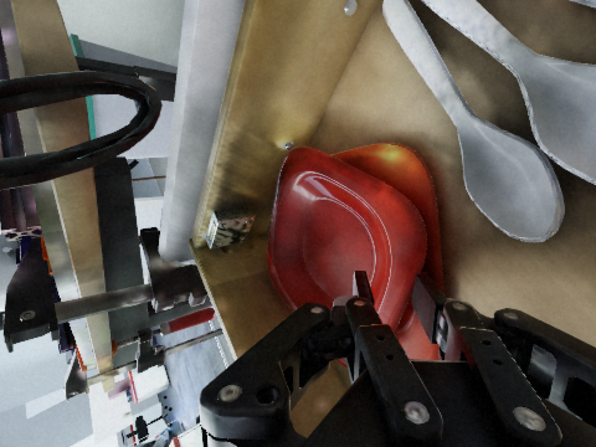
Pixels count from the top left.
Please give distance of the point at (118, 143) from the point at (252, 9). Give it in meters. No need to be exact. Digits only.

0.10

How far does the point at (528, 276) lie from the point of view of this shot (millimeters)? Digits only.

124

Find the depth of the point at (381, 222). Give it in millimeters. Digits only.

163

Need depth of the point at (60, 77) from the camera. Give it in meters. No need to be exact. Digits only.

0.09

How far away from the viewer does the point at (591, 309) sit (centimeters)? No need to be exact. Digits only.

11

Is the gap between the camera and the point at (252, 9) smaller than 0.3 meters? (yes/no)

yes

